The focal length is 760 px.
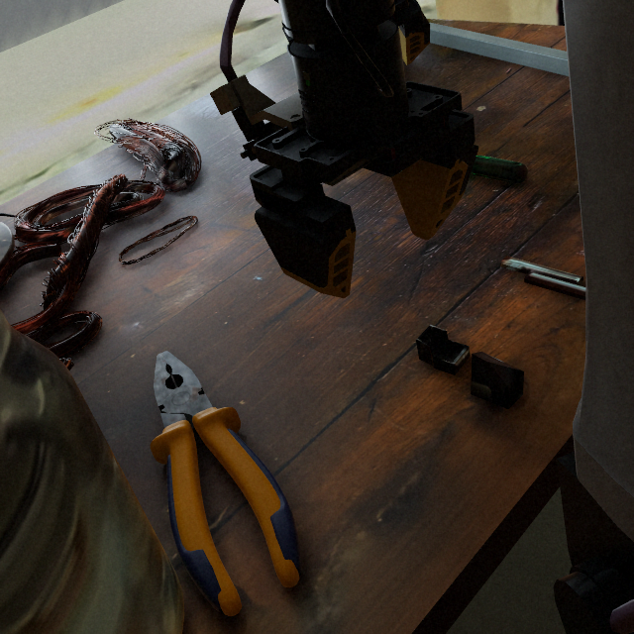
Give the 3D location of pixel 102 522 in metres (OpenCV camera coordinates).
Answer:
(-0.086, 0.083, 0.307)

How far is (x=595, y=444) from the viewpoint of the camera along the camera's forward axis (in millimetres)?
202

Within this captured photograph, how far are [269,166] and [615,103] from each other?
0.978 ft

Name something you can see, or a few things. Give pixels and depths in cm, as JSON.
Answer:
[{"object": "dark faceted block", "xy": [486, 382], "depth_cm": 45.7}, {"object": "copper wire tuft", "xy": [177, 149], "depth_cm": 80.2}, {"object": "yellow handled pliers", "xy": [186, 408], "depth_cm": 48.7}, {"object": "long light grey bar", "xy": [438, 34], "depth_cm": 98.0}]

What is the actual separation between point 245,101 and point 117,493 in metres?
0.252

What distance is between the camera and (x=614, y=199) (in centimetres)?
16.4

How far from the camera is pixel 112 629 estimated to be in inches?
12.58

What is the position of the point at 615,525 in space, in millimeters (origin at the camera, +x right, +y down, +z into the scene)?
(80, 56, 204)

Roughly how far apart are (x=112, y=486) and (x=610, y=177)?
237mm

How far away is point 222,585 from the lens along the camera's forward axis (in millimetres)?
381

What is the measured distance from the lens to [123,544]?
32.1cm

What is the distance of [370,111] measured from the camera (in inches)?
15.37

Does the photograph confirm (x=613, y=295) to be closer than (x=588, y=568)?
Yes

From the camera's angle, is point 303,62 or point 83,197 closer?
point 303,62

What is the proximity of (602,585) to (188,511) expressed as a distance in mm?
260

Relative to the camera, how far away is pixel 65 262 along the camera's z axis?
0.663 m

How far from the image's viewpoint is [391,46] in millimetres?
381

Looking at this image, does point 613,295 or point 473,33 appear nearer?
point 613,295
